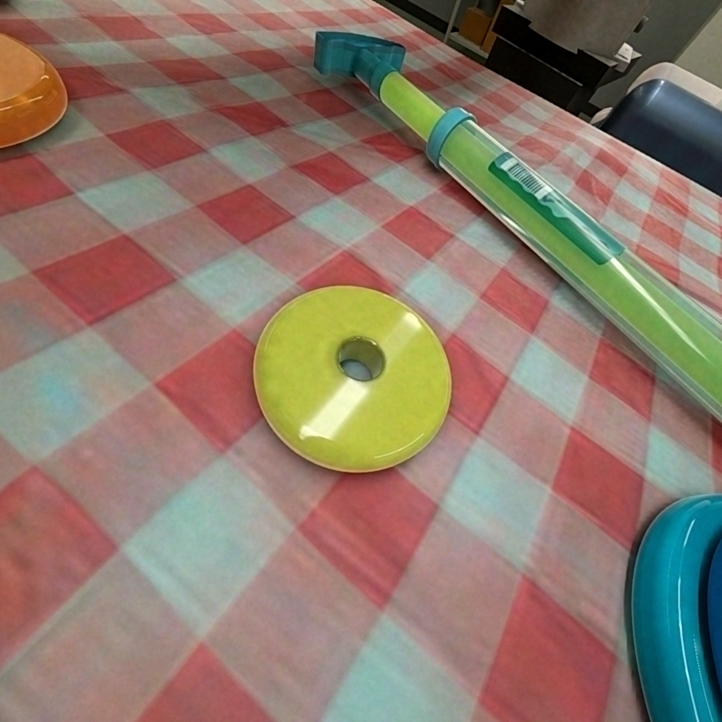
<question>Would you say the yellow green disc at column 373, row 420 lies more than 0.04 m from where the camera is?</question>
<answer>Yes.</answer>
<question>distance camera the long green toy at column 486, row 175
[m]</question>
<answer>0.163 m.</answer>
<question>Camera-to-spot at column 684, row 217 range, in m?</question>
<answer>0.248 m.</answer>
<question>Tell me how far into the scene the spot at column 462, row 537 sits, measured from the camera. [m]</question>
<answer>0.091 m.</answer>
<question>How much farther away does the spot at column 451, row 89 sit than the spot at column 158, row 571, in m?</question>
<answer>0.198 m.</answer>
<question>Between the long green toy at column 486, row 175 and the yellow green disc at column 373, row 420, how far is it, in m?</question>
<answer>0.158 m.</answer>
